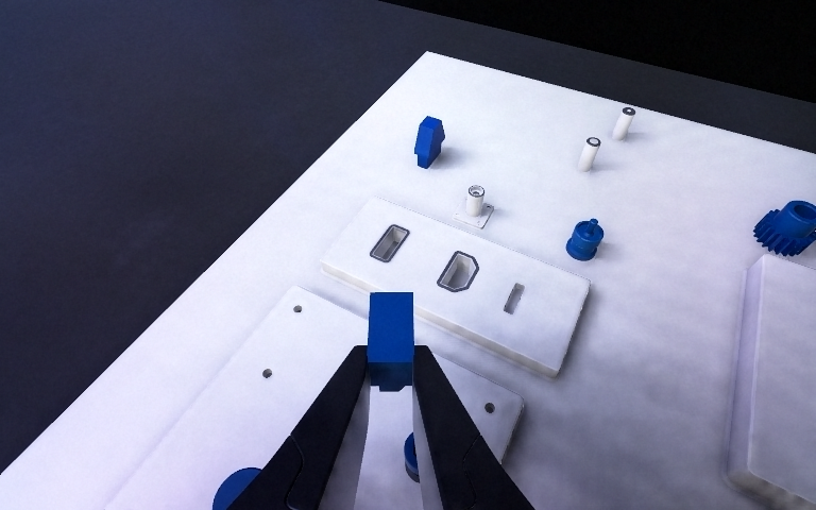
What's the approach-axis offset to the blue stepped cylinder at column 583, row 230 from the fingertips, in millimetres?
98 millimetres.
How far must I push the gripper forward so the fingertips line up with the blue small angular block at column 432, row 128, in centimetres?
Estimated 15.3 centimetres.
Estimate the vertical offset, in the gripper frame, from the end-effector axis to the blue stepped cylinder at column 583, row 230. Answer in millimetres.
It's 12 millimetres down in the gripper's frame.
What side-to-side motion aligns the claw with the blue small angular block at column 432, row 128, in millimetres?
Probably 19 millimetres to the right.
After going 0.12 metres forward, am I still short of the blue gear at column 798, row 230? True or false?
false
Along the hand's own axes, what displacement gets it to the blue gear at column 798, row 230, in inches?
Go 7.4 inches to the right, 0.4 inches down and 3.7 inches forward.
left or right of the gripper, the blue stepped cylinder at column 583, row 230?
From what I can see, right.
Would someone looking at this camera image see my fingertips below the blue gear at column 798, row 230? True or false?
True.
